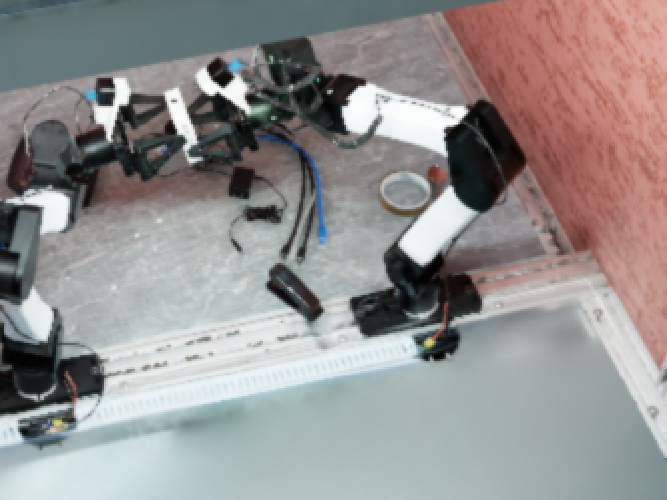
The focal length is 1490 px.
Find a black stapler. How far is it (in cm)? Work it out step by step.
Position in the image: (291, 289)
Edges: (269, 269), (316, 316)
Apparent span = √((316 - 269)² + (316 - 269)²) = 66 px
Real span ≈ 10.5 cm
Distance = focal length × real span / apparent span = 1490 × 10.5 / 66 = 237.0 cm
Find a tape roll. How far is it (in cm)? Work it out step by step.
Position in the image: (427, 202)
Edges: (378, 194), (431, 194)
Apparent span = 431 - 378 = 53 px
Real span ≈ 9.3 cm
Distance = focal length × real span / apparent span = 1490 × 9.3 / 53 = 261.5 cm
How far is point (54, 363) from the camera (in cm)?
219.3
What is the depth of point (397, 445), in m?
2.19
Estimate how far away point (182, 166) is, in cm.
258.9
